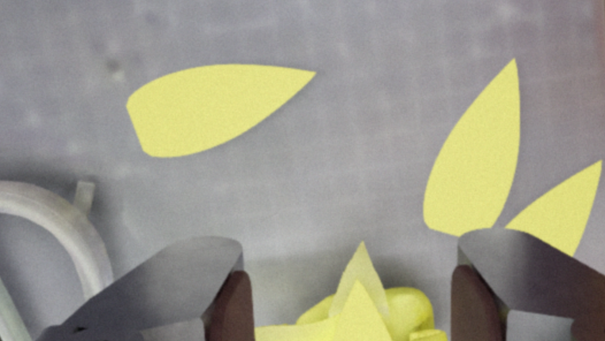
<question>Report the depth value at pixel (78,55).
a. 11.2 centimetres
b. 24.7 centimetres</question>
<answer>b</answer>
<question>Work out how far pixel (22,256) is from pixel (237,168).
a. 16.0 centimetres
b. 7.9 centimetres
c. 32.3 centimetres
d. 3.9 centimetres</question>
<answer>b</answer>
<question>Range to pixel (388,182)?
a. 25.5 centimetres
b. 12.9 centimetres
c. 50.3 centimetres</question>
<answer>a</answer>
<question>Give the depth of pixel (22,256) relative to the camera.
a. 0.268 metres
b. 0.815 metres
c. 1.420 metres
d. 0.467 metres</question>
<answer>a</answer>
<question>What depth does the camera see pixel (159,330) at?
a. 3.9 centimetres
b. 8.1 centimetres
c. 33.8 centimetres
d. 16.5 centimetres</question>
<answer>d</answer>
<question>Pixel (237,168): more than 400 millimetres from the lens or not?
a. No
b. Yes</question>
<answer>a</answer>
